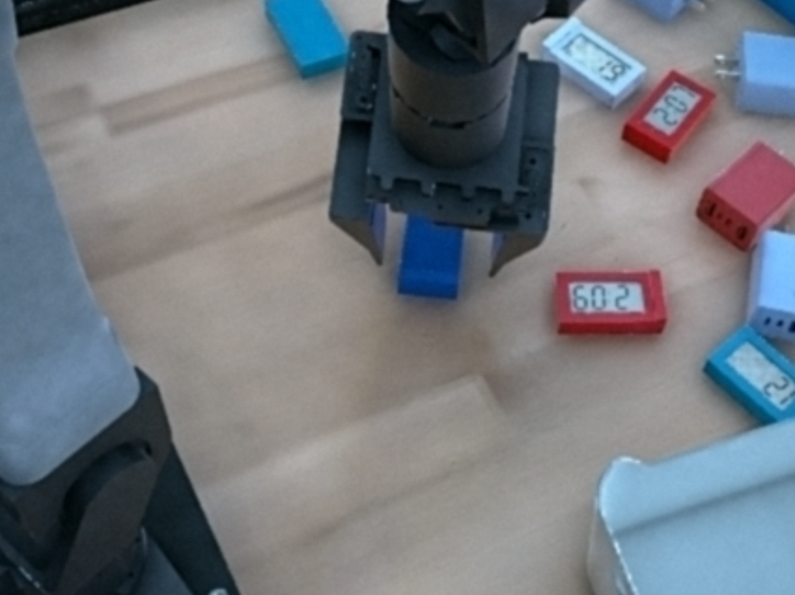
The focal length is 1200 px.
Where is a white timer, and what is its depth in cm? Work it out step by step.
Position in the image: (575, 41)
Opposite edges: (552, 35), (630, 91)
Size in pixels = √((630 - 552)² + (91 - 35)²) = 96 px
Real size ≈ 6.2 cm
Distance = focal length × real size / size in pixels = 1200 × 6.2 / 96 = 77.5 cm
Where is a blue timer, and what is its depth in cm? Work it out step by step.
Position in the image: (741, 362)
Opposite edges: (743, 408), (784, 358)
Size in pixels = √((784 - 743)² + (408 - 358)²) = 65 px
Real size ≈ 3.6 cm
Distance = focal length × real size / size in pixels = 1200 × 3.6 / 65 = 66.5 cm
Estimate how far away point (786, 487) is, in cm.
63.5
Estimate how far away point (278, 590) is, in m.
0.579
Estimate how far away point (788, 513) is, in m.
0.627
